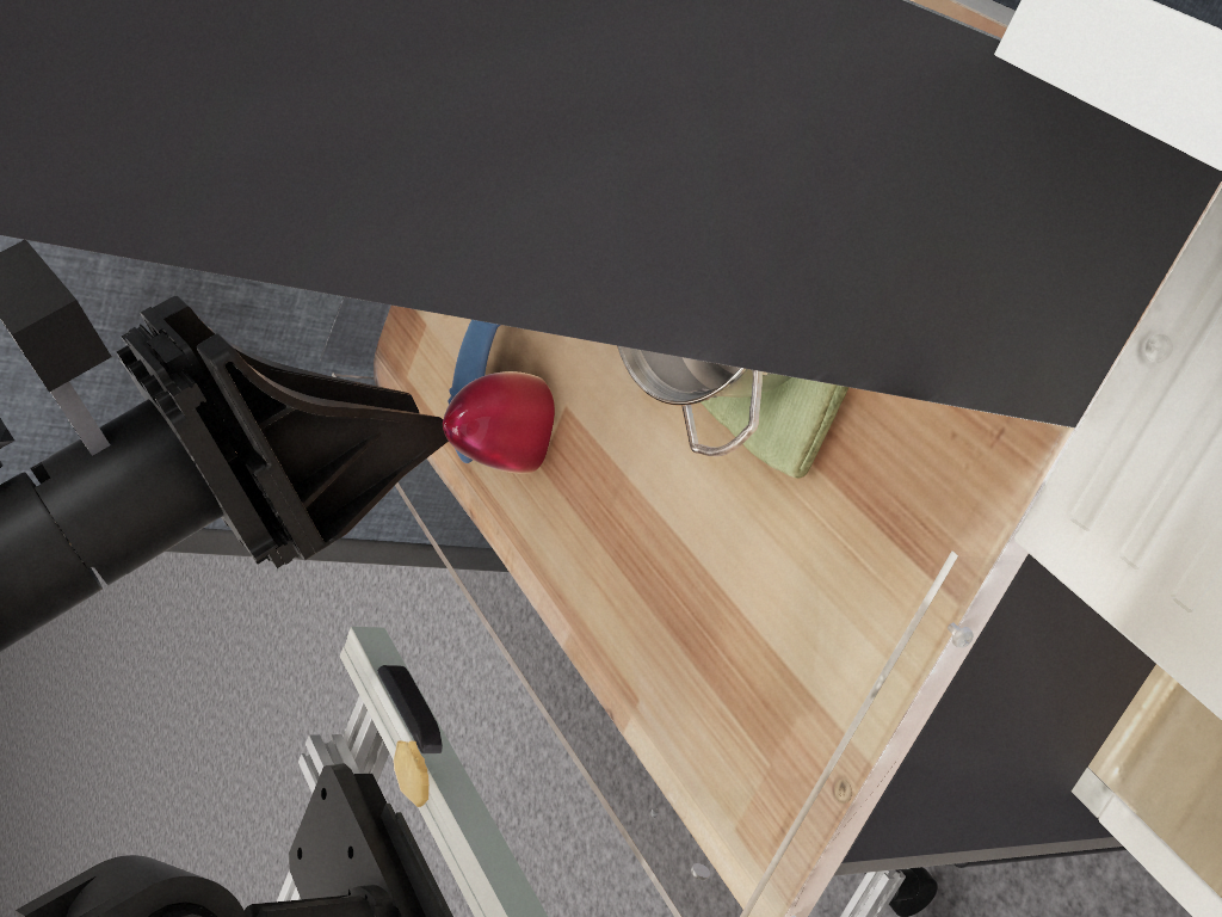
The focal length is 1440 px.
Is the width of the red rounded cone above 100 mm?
No.
